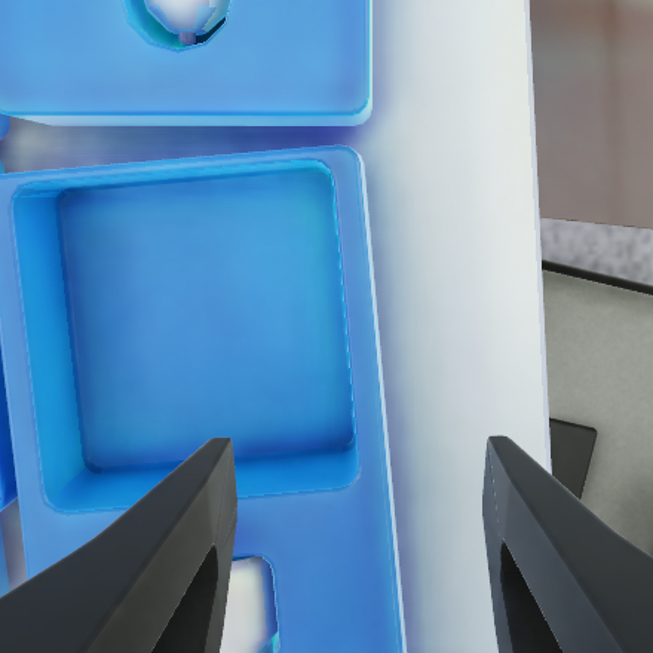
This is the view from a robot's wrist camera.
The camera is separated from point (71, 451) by 177 mm.
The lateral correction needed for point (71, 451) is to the left.
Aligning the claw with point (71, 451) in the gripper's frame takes 68 mm left and 41 mm down.
